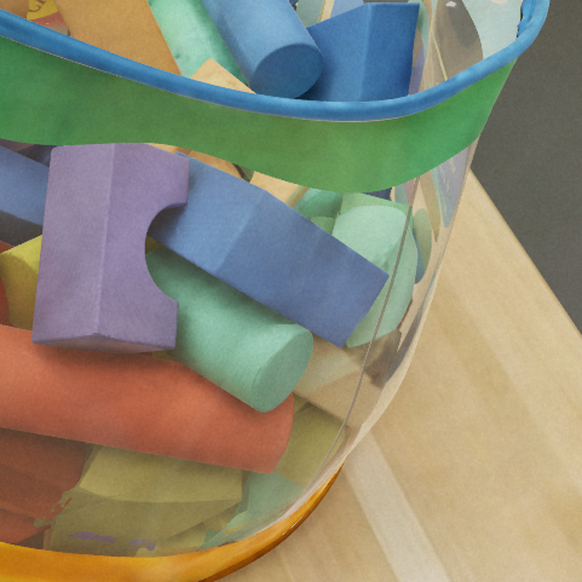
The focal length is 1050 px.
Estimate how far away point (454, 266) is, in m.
0.700
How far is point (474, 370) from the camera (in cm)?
64.9
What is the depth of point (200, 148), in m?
0.323
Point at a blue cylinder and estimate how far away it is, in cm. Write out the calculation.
Position in the image: (259, 50)
Edges: (225, 43), (290, 3)
Apparent size = √((290 − 225)² + (43 − 3)²) = 76 px
Physical size ≈ 3.8 cm
Depth = focal length × physical size / apparent size = 1050 × 3.8 / 76 = 52.5 cm
